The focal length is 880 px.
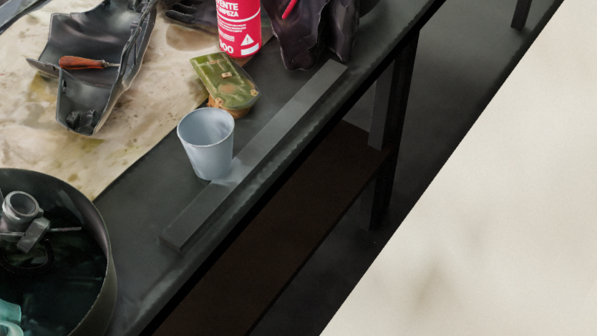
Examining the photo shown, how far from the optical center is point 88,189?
1488mm

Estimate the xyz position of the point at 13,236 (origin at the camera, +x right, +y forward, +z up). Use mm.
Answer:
(-432, 1333, -103)

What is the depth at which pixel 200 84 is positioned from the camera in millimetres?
1672

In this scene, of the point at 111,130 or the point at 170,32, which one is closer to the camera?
the point at 111,130

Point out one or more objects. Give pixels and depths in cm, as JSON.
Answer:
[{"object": "green elongated slab", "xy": [226, 82], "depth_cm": 162.9}, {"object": "silver carburettor", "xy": [8, 213], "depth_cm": 130.6}, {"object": "black cowl", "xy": [81, 110], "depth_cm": 158.2}, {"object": "light blue-grey container", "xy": [207, 157], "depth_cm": 145.9}, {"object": "black cloth", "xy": [301, 27], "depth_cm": 167.6}, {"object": "red solvent can", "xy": [239, 2], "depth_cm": 162.7}]

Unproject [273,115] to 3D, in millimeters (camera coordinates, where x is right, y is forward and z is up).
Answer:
(-46, 1629, 97)

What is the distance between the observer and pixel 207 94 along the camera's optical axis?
5.436 ft

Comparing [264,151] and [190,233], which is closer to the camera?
[190,233]

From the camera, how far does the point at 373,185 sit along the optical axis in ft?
7.53

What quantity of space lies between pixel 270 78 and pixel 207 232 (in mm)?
384

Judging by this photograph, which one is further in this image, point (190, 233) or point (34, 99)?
point (34, 99)

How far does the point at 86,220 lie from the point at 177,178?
0.18 meters

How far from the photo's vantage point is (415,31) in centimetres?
184.0

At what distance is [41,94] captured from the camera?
165.2 cm

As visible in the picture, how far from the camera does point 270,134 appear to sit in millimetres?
1579

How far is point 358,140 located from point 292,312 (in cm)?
47.7

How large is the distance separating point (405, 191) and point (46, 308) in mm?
1408

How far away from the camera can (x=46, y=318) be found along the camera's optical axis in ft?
4.33
